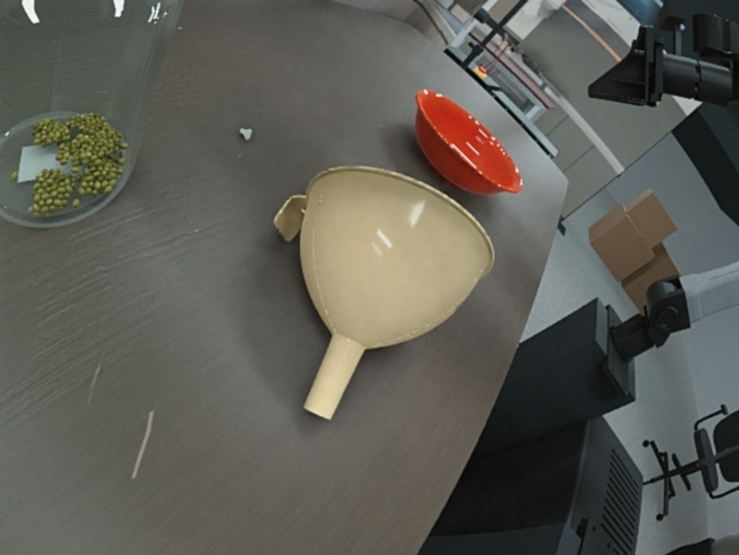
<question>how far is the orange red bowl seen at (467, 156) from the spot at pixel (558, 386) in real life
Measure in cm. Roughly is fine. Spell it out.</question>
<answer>Thirty-nine centimetres.</answer>
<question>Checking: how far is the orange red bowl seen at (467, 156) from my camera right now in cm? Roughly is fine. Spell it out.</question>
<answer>Forty-nine centimetres.</answer>
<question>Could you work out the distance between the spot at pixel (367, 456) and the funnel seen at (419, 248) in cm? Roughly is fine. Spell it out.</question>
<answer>Twelve centimetres.</answer>
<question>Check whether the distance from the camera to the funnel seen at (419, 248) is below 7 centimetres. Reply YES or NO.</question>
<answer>NO.</answer>
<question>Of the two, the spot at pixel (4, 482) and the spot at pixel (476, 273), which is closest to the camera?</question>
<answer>The spot at pixel (4, 482).</answer>
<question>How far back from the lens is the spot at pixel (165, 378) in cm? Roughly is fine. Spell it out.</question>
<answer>Sixteen centimetres.</answer>
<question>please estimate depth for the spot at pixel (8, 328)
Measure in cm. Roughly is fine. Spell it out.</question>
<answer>Twelve centimetres.</answer>
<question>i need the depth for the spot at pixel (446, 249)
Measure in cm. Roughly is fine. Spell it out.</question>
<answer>Seventeen centimetres.</answer>
